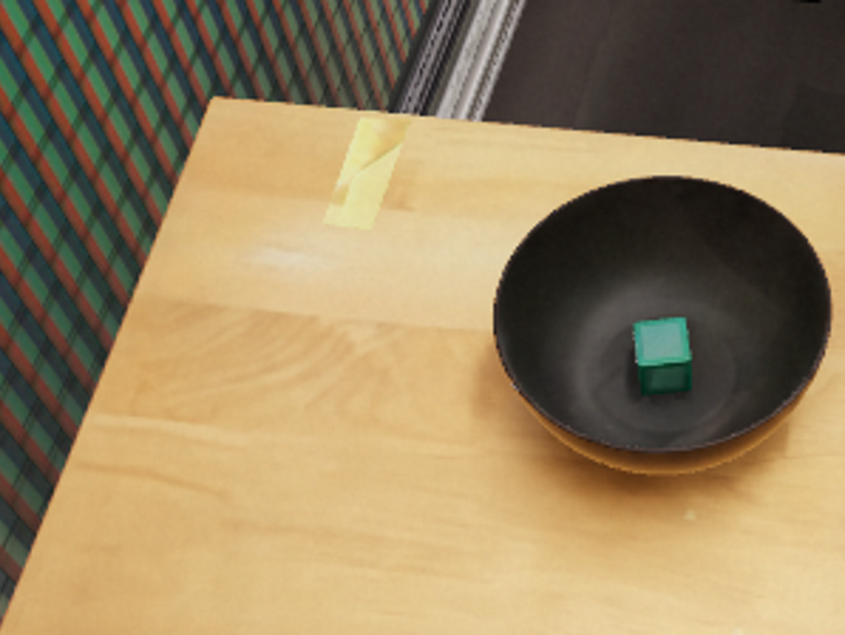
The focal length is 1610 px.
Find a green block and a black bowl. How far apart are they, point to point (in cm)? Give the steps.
Green block: at (670, 344), depth ≈ 83.4 cm
Black bowl: at (732, 279), depth ≈ 87.7 cm
Difference across the image ≈ 5.1 cm
Depth difference = 87.7 − 83.4 = 4.3 cm
Total distance = √(difference across the image² + depth difference²) = √(5.1² + 4.3²) = 6.7 cm
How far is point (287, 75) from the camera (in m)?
1.572
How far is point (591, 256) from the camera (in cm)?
87.4
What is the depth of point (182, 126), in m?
1.387
